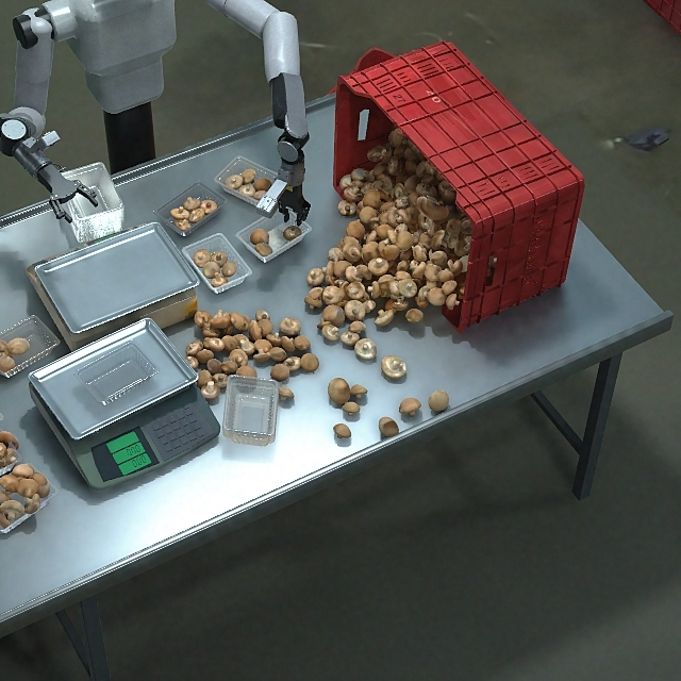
Input: Depth ordering question: the surface at (471,486) in front of the dark digital scale @ (150,429) relative to the camera?
1) No 2) Yes
Output: 1
Input: What is the true 3D distance from the dark digital scale @ (150,429) to the filled tray @ (200,194)?
1) 148 centimetres 2) 82 centimetres 3) 45 centimetres 4) 268 centimetres
Output: 2
Input: What's the camera depth reading for the filled tray @ (200,194)?
1) 437 centimetres 2) 929 centimetres
Output: 1
Input: Compute the depth of the scale weighing pan @ (97,299) in camera coordinates.
1) 742 centimetres 2) 400 centimetres
Output: 2
Input: Tell me how far into the scene the large red crate @ (444,82) sits, measured from the camera.
1) 411 centimetres 2) 44 centimetres 3) 93 centimetres 4) 195 centimetres
Output: 1
Input: What is the true 3D distance from the scale weighing pan @ (97,299) to the large red crate @ (444,82)?
1) 100 centimetres 2) 177 centimetres
Output: 1
Input: Give the depth of the surface at (17,300) relative to the camera.
1) 223 centimetres 2) 765 centimetres 3) 1415 centimetres 4) 413 centimetres
Output: 4
